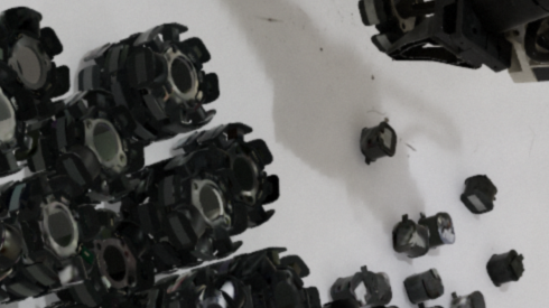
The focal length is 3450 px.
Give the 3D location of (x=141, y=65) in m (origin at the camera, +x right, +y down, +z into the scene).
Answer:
(-0.100, -0.067, 2.614)

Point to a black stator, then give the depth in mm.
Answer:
(182, 188), 2609 mm

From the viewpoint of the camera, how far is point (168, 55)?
8.647 feet

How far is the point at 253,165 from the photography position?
2734mm

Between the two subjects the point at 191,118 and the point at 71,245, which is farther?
the point at 191,118

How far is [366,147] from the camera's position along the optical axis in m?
2.942

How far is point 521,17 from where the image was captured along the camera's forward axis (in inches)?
106.76

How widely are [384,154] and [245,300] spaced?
35.1 cm

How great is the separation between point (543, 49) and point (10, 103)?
0.527 metres

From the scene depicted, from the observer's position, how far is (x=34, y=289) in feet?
8.116

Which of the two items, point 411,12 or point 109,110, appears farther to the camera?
point 411,12

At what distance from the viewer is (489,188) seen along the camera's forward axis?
305.7 cm

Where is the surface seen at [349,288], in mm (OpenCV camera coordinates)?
(61, 111, 2840)

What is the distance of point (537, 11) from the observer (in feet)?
8.866

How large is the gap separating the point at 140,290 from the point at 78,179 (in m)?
0.099

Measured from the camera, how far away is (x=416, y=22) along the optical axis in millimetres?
2824

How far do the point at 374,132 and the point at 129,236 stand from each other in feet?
1.395
